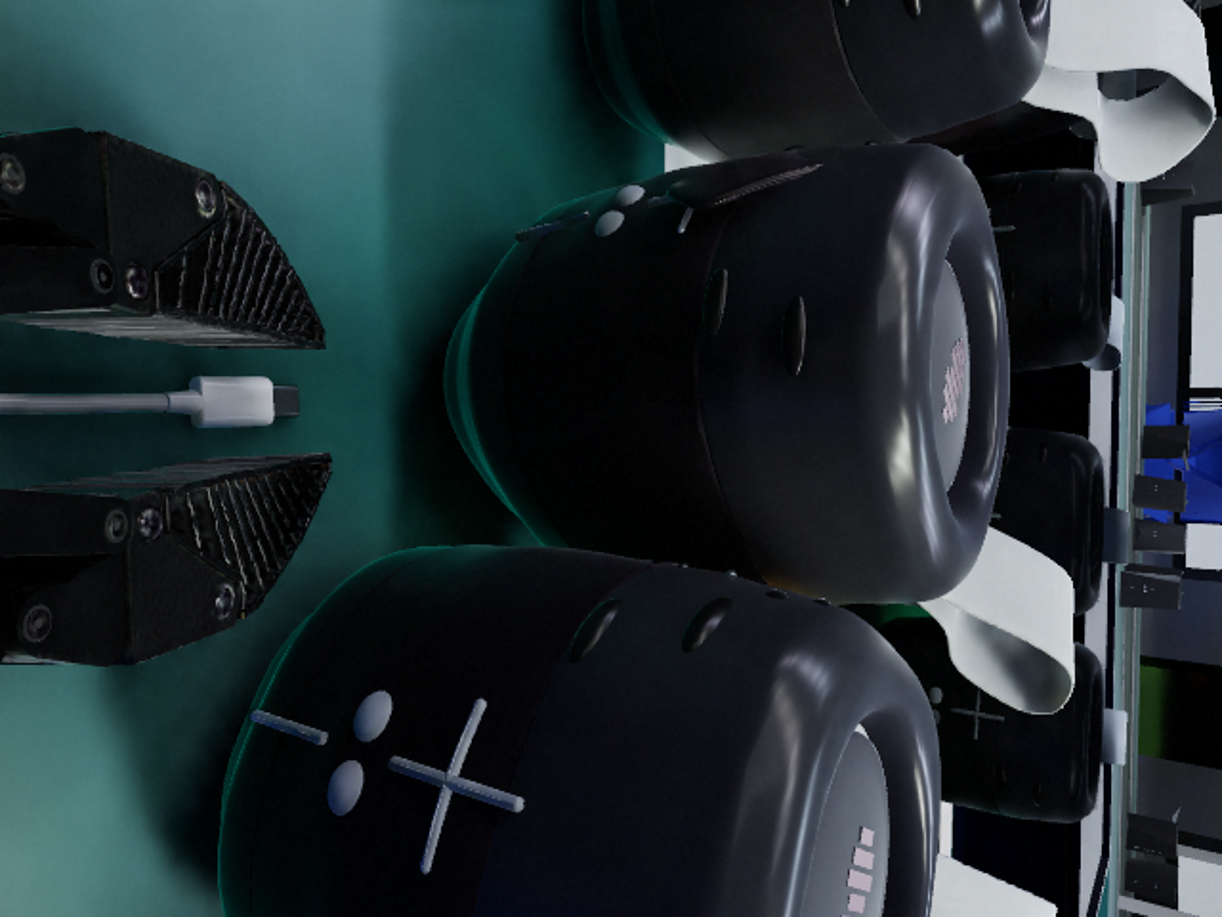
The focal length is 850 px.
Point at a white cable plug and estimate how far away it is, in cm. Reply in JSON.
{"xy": [251, 409], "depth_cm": 19.9}
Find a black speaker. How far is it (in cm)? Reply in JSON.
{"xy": [634, 325], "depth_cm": 19.4}
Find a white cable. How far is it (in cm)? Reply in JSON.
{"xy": [142, 400], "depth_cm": 17.9}
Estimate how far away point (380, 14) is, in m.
0.235
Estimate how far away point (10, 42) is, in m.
0.163
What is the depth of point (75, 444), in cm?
17.4
